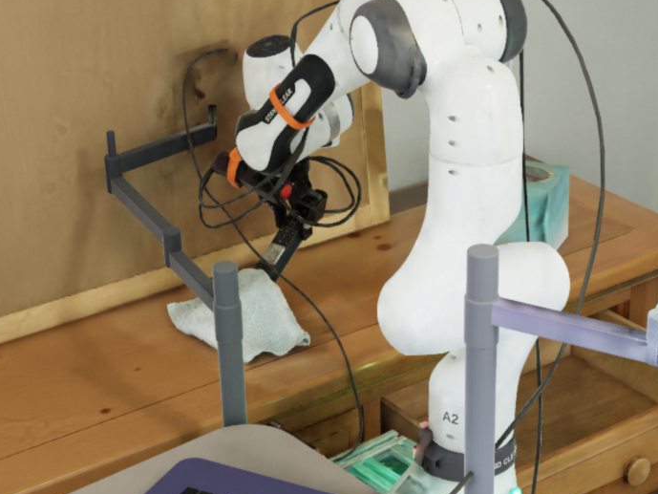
**Question:** What depth does the camera see the surface at (400, 189) at (m)?
**Answer:** 2.75

**Question:** Depth of the surface at (187, 306) from the viewer (m)?
**Answer:** 2.33

**Question:** What is the distance between the camera and the surface at (244, 310) (m)?
**Answer:** 2.26

**Question:** Along the viewing direction, how far away is the surface at (137, 197) (m)?
**Answer:** 2.12

**Question:** Tell me the distance from the viewpoint to the surface at (640, 419). Give it in m.
**Answer:** 2.23

**Question:** The surface at (265, 188) is how far from the camera (m)?
**Answer:** 2.16

**Question:** Would you say the surface at (616, 479) sits under 5 m away from the camera? Answer yes or no.
**Answer:** yes

